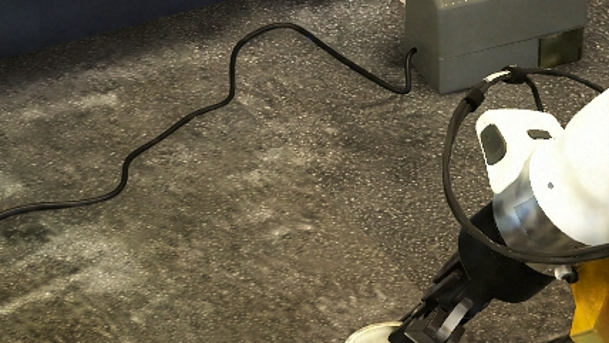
Q: Straight-line distance, point (346, 22) to point (604, 143) (m)?
A: 0.78
Q: In this image, which is closer: point (604, 143) or point (545, 330)?
A: point (604, 143)
Q: nearer the camera? point (346, 22) or point (110, 309)
A: point (110, 309)
Q: 1 metre: is point (473, 127) farther than that from the camera?
A: Yep.
Q: What depth does the camera see point (401, 235) at (m)?
A: 2.16
Q: Point (401, 235) and point (473, 127): distance (m)?
A: 0.19
Q: Give me the range from the camera to point (392, 157). [m]
A: 2.27
